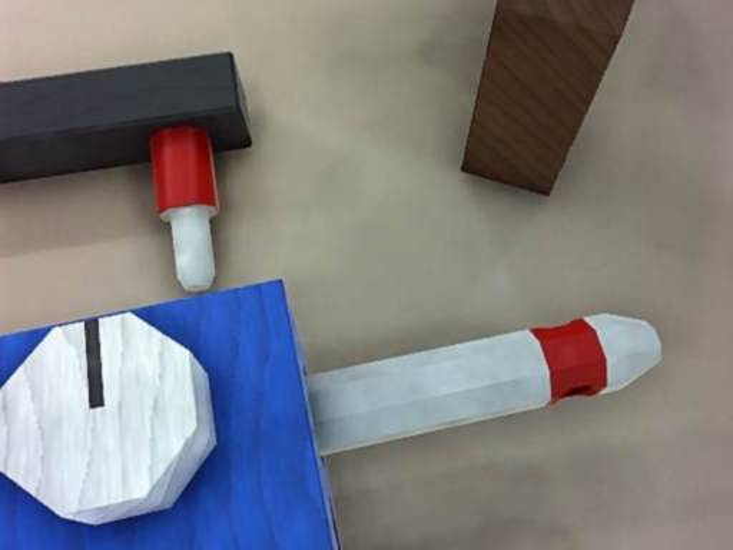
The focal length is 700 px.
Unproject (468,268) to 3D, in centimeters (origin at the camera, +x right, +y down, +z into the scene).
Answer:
(2.6, -0.2, 17.5)

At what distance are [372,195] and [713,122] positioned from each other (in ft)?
0.318

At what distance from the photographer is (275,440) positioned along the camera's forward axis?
104 mm

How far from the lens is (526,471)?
15.4 cm

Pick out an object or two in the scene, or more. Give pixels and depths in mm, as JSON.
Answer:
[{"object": "power bar", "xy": [85, 122], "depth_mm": 164}]

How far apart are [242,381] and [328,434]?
0.082 ft

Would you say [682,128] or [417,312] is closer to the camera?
[417,312]

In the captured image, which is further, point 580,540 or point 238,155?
point 238,155

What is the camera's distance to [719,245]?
177mm

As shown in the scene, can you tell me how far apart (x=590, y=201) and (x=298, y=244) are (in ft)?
0.252

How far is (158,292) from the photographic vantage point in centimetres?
17.2

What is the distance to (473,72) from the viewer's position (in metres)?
0.200

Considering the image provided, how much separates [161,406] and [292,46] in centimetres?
13.9

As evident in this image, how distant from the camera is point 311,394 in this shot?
126 mm

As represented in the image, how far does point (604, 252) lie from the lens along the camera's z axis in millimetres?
176

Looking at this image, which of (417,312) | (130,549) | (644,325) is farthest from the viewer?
(417,312)

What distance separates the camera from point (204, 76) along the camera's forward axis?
16.8 cm

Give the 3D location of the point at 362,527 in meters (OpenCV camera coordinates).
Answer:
(-0.001, 0.054, 0.150)
